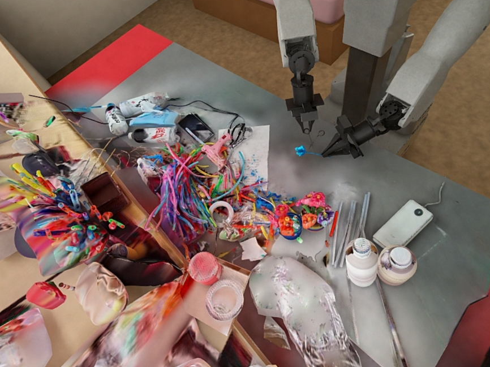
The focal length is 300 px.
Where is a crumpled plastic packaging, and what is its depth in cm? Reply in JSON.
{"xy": [320, 352], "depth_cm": 62.2}
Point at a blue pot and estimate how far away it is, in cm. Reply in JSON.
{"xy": [286, 226], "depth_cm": 70.7}
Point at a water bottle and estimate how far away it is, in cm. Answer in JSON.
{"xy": [116, 117], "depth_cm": 111.6}
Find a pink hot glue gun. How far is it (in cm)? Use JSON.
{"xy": [216, 155], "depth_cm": 97.5}
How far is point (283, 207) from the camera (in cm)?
77.2
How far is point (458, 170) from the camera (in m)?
1.61
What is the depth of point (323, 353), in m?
0.62
